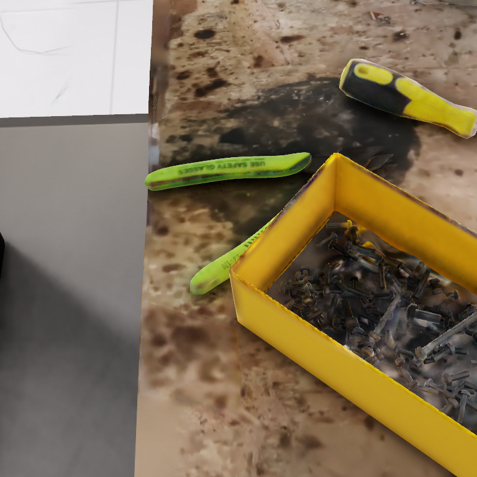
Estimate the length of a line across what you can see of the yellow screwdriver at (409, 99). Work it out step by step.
Actual span ≈ 2.1 cm
Edges: (403, 116), (417, 82)
Span in the image = sqrt((417 - 403)^2 + (116 - 82)^2) = 37 px
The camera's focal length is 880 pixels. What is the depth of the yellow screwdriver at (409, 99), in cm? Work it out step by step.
Distance from the camera = focal length * actual span / span in the image = 880 * 2.1 / 37 = 49.9 cm
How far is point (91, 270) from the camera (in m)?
1.106
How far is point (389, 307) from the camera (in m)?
0.433
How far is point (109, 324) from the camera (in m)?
1.066
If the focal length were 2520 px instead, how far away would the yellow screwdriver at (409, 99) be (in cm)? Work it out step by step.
Distance from the camera = focal length * actual span / span in the image = 2520 * 2.1 / 37 = 143.0 cm
